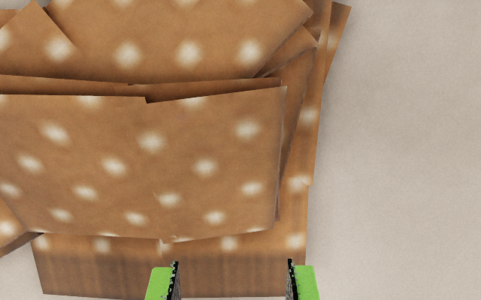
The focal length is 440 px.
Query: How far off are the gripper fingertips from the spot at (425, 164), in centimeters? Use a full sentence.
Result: The straight-line distance between the gripper tips and the spot at (425, 164) is 13.4 cm.
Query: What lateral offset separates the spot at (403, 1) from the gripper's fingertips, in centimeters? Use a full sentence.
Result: Compared with the fingertips, the spot at (403, 1) sits off to the side by 7.7 cm right.
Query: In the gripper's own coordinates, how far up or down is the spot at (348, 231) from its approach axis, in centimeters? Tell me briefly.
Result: Shift 3.8 cm down.
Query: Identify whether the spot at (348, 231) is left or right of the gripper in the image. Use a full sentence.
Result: In this image, the spot at (348, 231) sits on the gripper's right.
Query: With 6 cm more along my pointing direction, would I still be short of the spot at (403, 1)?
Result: yes
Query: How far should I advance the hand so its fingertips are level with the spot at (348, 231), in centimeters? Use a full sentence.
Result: Ignoring sideways offset, the spot at (348, 231) is ahead of the fingertips along the gripper's pointing direction by 8.8 cm.
